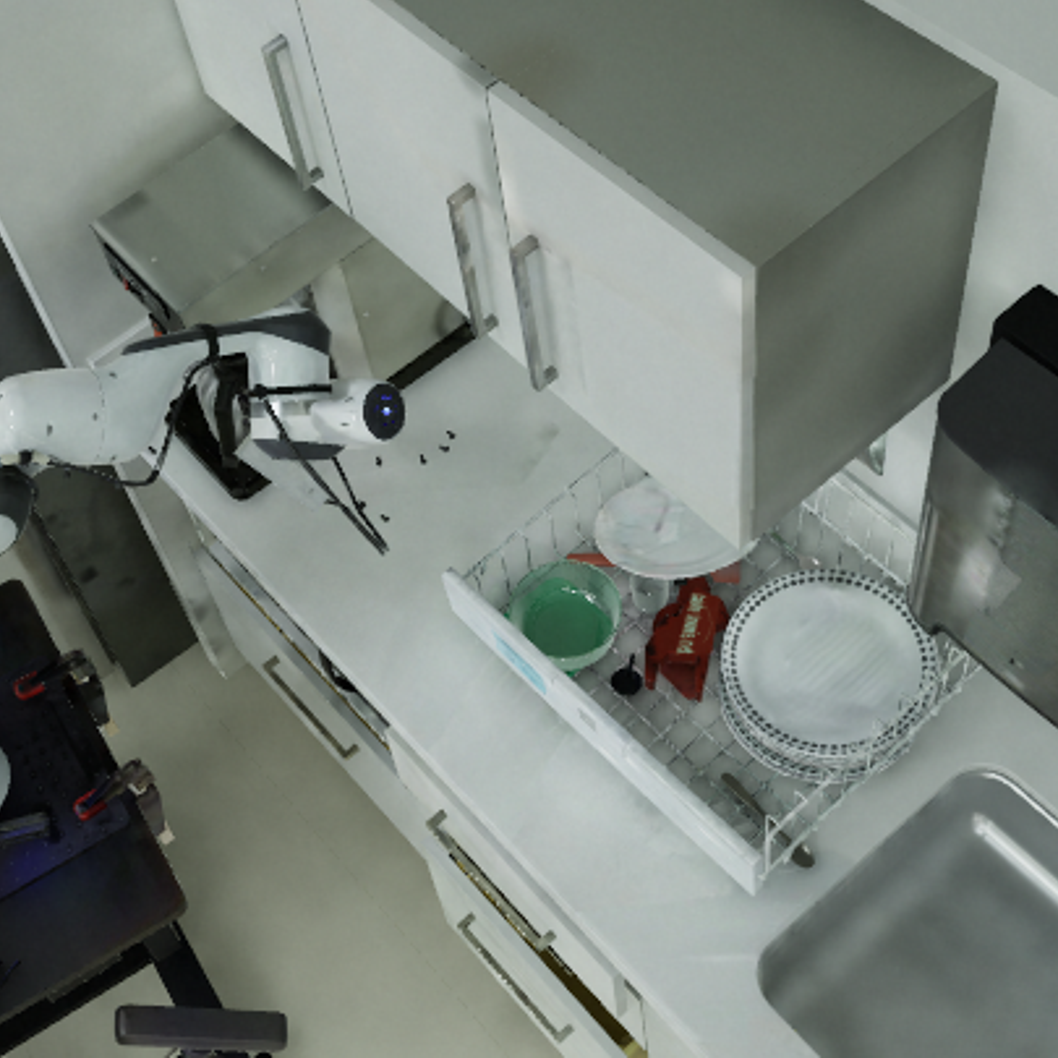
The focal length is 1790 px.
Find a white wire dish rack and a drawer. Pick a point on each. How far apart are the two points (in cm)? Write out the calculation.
White wire dish rack: pixel (583, 706), depth: about 220.6 cm
Drawer: pixel (552, 920), depth: about 226.5 cm
Gap across the image: about 28.2 cm
Depth gap = 226.5 - 220.6 = 5.9 cm
Straight-line distance = sqrt(gap across the image^2 + depth gap^2) = sqrt(28.2^2 + 5.9^2) = 28.8 cm
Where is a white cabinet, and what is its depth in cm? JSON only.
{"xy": [643, 335], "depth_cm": 177.9}
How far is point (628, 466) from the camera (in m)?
2.558
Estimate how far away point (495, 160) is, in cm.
181.1
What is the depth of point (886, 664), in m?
2.257
